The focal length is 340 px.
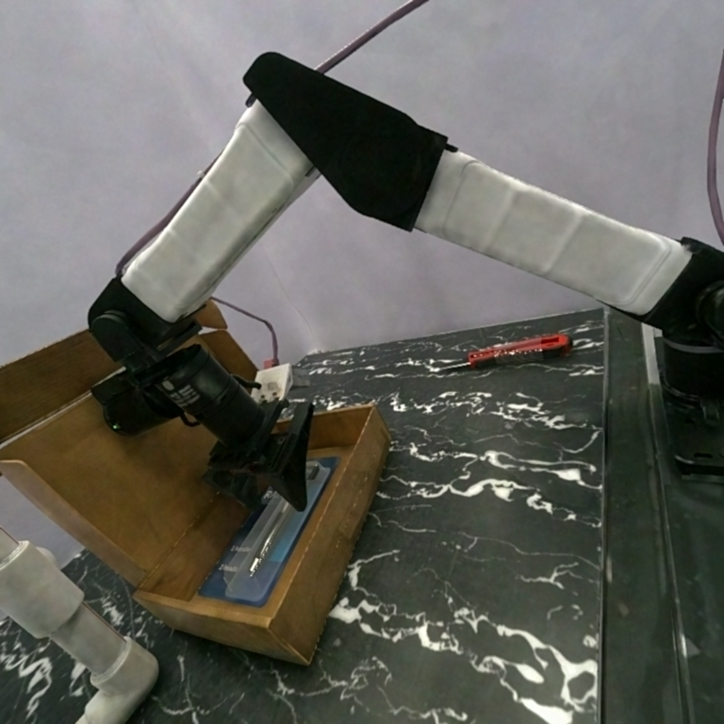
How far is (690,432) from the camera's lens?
290 millimetres

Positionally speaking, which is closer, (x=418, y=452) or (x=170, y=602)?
(x=170, y=602)

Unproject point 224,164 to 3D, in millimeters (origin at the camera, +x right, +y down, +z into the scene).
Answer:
(-98, -141, 245)

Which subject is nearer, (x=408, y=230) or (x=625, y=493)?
(x=408, y=230)

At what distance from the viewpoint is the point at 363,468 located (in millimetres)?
394

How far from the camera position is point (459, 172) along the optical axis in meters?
0.231

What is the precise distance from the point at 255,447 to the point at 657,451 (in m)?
0.380

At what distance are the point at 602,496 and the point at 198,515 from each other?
0.420 metres

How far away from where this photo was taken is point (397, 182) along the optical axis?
0.738 ft

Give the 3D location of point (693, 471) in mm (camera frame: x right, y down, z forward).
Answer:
(260, 86, 270)

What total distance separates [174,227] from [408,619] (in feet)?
1.173

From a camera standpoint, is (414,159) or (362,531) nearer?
(414,159)

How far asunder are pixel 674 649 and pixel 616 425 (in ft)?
0.667

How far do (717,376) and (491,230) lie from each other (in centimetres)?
23.2

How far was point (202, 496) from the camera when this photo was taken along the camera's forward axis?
417mm

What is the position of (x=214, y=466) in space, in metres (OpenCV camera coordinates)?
(-0.162, 0.114, 0.377)

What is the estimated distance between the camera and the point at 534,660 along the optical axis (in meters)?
0.220

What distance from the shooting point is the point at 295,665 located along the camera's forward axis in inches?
10.91

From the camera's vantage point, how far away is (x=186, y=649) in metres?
0.331

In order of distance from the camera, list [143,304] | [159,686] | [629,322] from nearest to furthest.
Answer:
[143,304]
[159,686]
[629,322]

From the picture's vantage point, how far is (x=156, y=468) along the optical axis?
0.390 metres

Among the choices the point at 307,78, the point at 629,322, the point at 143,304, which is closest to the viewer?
the point at 307,78

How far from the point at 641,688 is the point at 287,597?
0.229 metres
